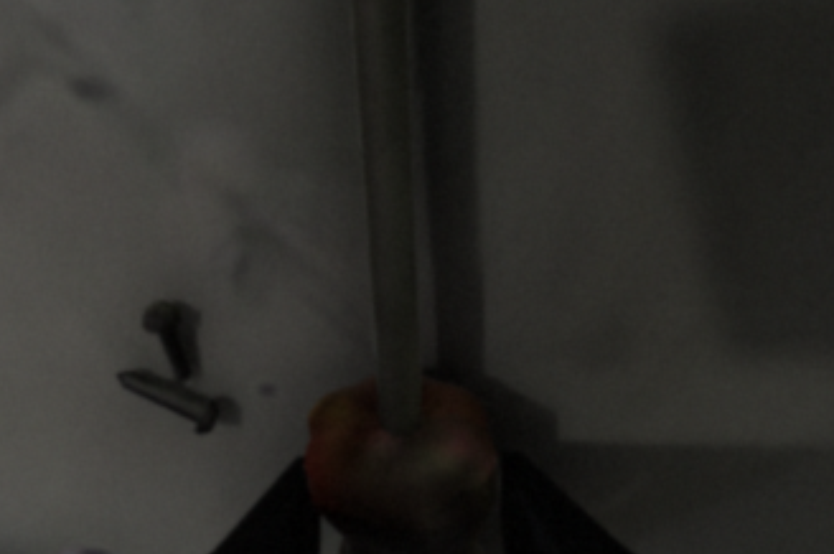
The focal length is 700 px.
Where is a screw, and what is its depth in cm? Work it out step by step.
Pixel: (207, 423)
Edge pixels: (122, 387), (218, 421)
Apparent span = sqrt((218 - 122)^2 + (421 - 387)^2) = 102 px
True span ≈ 1.5 cm
Distance = focal length * true span / apparent span = 700 * 1.5 / 102 = 10.3 cm
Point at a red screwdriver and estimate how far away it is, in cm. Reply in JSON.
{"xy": [428, 435], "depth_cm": 8.9}
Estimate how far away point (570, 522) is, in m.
0.082
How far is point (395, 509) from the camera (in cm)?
8.3
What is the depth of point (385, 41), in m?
0.067
